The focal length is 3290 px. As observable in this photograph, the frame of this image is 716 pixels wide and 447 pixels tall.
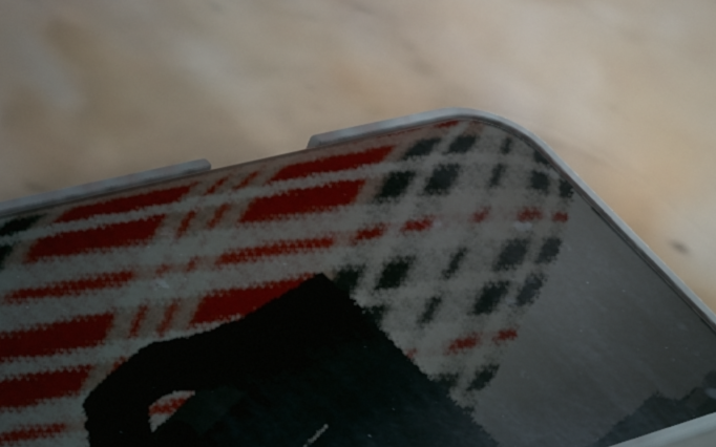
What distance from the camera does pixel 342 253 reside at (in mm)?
484

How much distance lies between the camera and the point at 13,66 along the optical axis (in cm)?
51.9

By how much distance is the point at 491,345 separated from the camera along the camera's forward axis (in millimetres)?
479

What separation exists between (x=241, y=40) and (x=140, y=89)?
27 mm

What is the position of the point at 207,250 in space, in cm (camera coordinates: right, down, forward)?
(-2.2, 0.4, 47.4)

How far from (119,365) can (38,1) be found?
106 mm

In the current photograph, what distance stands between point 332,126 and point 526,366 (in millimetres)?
72

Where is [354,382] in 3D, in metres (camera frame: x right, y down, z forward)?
(-0.001, 0.022, 0.462)

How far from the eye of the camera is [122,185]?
1.569 feet

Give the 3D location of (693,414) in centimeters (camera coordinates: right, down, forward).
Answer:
(4.9, 2.8, 48.2)

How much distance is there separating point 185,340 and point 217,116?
0.248 feet

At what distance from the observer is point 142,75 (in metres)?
0.53

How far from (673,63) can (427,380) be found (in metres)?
0.13

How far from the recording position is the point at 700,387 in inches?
19.20

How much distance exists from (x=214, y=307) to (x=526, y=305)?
0.05m

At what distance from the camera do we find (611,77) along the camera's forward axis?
571 mm

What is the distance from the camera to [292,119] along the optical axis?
1.741ft

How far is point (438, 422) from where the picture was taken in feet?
1.51
